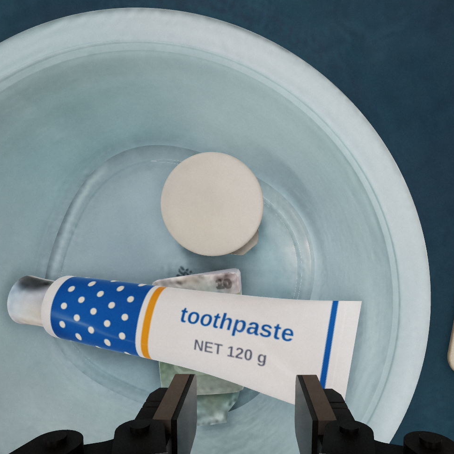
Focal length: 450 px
- What lateral and vertical jog brings the TCP onto the line toward the surface at 428,21?
- right 10.9 centimeters, then up 17.8 centimeters
- What distance along the pointing axis separates the jaws from the surface at 428,21?
- 14.3 centimeters
- Could you tell me the side and height adjustment to line the gripper up with the surface at 253,44?
- right 0.3 centimeters, then up 13.4 centimeters
- Distance the end effector must still advance to draw even with the surface at 253,44?
- 5.4 centimeters
